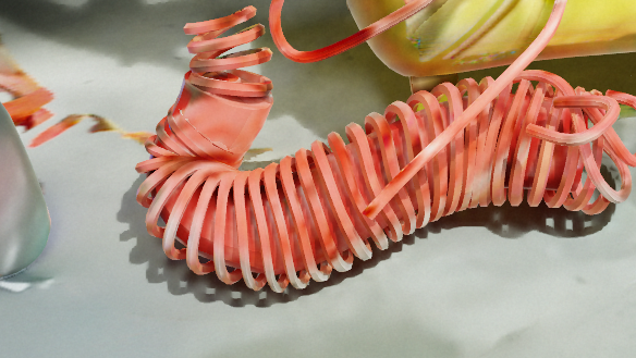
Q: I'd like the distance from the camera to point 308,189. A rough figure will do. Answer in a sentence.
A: The range from the camera to point 308,189 is 99 cm.
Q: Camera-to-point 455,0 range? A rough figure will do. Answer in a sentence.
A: The distance from the camera to point 455,0 is 95 cm.
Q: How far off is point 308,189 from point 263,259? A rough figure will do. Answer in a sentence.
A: Going straight from point 263,259 to point 308,189 covers 6 cm.
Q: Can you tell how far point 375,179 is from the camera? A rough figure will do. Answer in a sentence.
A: Along the camera's viewing axis, point 375,179 is 99 cm out.
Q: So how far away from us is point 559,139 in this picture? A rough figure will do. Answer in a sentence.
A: The estimated depth of point 559,139 from the camera is 93 cm.
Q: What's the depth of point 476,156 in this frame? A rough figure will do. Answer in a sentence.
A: Looking through the camera, point 476,156 is about 100 cm away.
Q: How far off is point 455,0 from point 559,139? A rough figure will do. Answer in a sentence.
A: A string stretched from point 559,139 to point 455,0 would measure 13 cm.
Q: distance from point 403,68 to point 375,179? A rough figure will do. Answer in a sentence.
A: The estimated distance from point 375,179 to point 403,68 is 10 cm.
